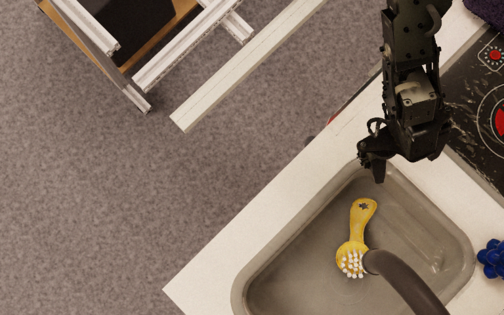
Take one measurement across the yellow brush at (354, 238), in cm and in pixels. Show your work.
Actual span ≈ 9.7 cm
Edges: (349, 276), (361, 197)
Apparent span = √((361 - 349)² + (276 - 197)²) = 80 px
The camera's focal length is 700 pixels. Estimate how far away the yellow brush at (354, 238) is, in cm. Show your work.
Depth = focal length × actual span / apparent span = 700 × 9.7 / 80 = 84.9 cm
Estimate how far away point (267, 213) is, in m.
0.783
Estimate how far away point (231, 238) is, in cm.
77.9
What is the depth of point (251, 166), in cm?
143.8
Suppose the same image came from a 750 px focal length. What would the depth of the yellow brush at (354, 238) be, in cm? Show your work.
Depth = focal length × actual span / apparent span = 750 × 9.7 / 80 = 90.9 cm
